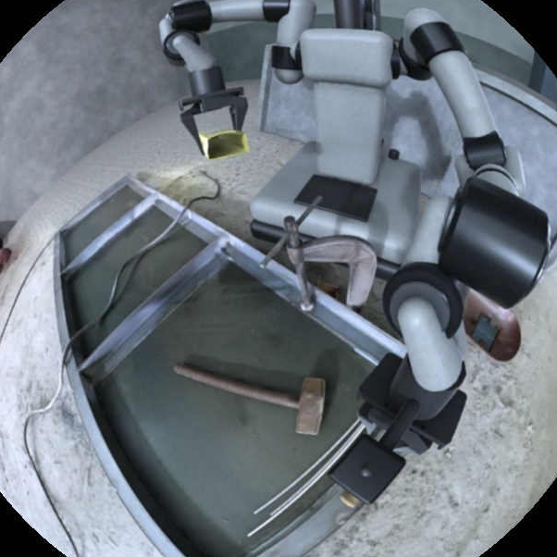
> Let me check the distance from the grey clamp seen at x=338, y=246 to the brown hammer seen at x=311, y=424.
The real-world distance between the grey clamp seen at x=338, y=246 and the brown hammer seen at x=311, y=424 is approximately 11.5 in.
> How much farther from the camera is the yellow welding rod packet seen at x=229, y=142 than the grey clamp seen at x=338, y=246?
Subtracting the depth of the grey clamp seen at x=338, y=246 from that of the yellow welding rod packet seen at x=229, y=142 gives 3.5 in.
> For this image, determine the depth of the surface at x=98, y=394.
Looking through the camera, the surface at x=98, y=394 is about 18.0 in away.
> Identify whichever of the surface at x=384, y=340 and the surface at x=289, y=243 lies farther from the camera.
Of the surface at x=384, y=340 and the surface at x=289, y=243, the more distant from the viewpoint is the surface at x=384, y=340.
